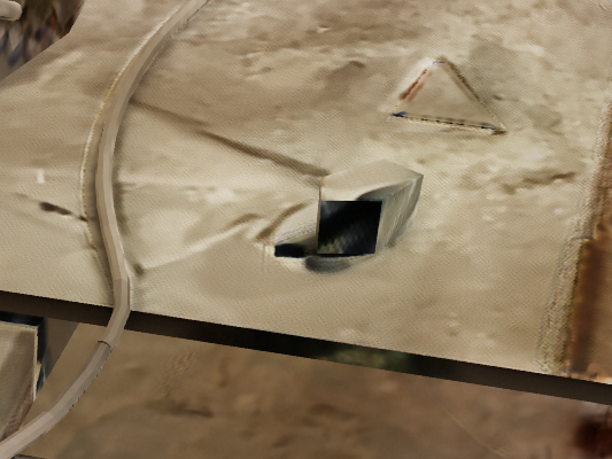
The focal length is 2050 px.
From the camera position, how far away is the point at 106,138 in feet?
4.39

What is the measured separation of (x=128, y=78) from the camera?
1.40 m

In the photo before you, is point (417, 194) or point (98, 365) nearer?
point (98, 365)

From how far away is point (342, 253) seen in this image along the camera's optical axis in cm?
126.2

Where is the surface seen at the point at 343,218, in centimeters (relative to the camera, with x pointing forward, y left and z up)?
(124.6, -2.3, 0.7)

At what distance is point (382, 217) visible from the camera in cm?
124.7

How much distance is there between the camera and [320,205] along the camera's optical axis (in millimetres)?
1240

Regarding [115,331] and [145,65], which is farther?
[145,65]

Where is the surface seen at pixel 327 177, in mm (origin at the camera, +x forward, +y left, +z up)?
(1257, -13, 32)

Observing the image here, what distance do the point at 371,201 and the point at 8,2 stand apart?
0.46m

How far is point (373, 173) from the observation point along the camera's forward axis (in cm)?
126.0

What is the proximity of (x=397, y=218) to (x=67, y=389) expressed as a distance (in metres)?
0.24

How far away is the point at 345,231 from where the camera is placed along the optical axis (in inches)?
49.28

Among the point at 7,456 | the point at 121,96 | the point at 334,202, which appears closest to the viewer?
the point at 7,456

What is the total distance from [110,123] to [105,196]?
82 mm

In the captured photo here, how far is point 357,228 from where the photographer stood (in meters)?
1.25

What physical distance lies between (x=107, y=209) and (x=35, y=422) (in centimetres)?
18.1
